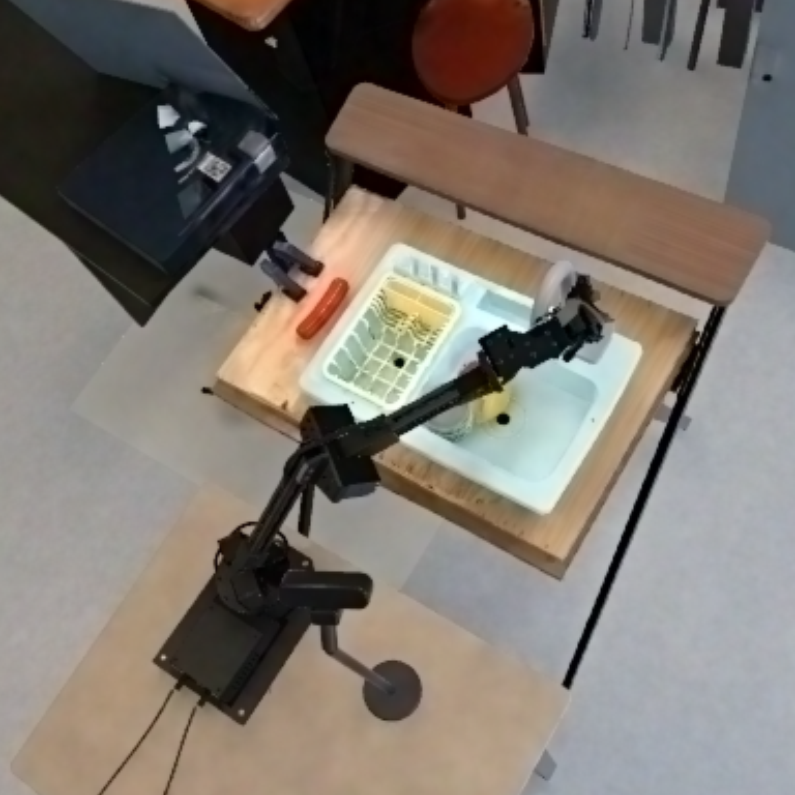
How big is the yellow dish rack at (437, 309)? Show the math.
True size ≈ 18.3 cm
Edge pixels: (355, 395), (426, 288)
Apparent size = √((426 - 355)² + (395 - 288)²) = 128 px
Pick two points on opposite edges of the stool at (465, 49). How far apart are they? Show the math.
True size ≈ 25.2 cm
Edge pixels: (412, 47), (529, 53)
Apparent size = √((529 - 412)² + (53 - 47)²) = 117 px
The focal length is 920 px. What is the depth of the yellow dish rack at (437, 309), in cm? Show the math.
Distance = focal length · true size / apparent size = 920 · 18.3 / 128 = 131.5 cm
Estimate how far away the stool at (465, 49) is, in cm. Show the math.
Distance = focal length · true size / apparent size = 920 · 25.2 / 117 = 198.2 cm
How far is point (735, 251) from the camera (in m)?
1.186
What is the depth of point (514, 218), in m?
1.270
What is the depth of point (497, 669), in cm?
115.6
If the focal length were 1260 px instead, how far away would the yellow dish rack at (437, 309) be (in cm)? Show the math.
Distance = focal length · true size / apparent size = 1260 · 18.3 / 128 = 180.1 cm
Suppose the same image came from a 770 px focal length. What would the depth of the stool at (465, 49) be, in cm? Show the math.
Distance = focal length · true size / apparent size = 770 · 25.2 / 117 = 165.8 cm
